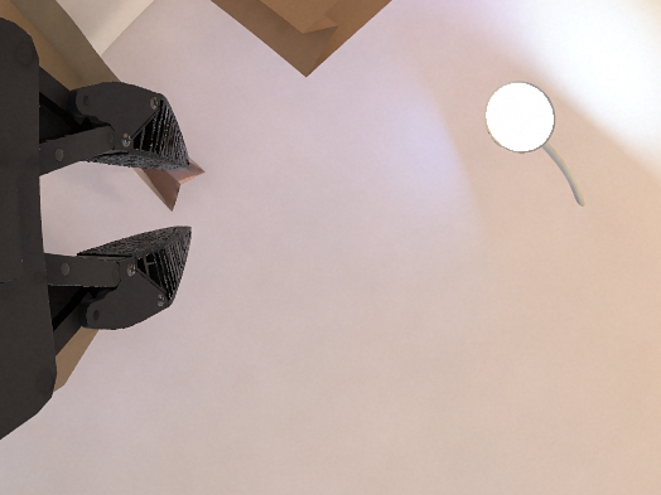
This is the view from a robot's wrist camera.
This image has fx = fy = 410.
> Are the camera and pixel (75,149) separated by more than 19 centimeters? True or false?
False.
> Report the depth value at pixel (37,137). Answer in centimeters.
Depth: 6.5 centimeters.
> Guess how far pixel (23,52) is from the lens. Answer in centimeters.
It's roughly 5.7 centimeters from the lens.
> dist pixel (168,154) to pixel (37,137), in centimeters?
About 9.0 centimeters.
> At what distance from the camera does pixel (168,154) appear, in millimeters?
Its depth is about 153 millimeters.
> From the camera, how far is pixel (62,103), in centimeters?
Close to 9.2 centimeters.
